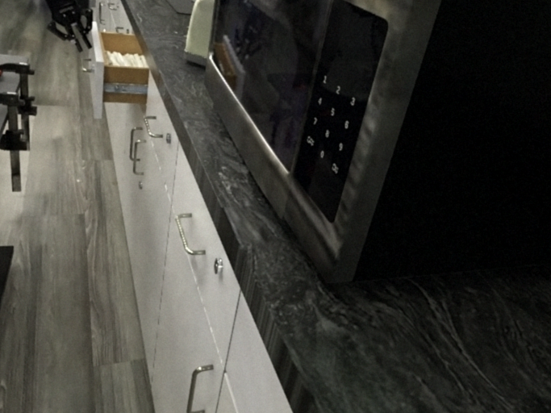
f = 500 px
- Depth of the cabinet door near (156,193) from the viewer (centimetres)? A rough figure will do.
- 119 cm.
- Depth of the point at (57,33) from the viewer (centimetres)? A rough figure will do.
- 130 cm.
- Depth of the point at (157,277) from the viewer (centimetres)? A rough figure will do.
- 119 cm.
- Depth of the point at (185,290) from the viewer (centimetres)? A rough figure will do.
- 92 cm.
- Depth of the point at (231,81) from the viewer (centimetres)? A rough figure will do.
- 80 cm.
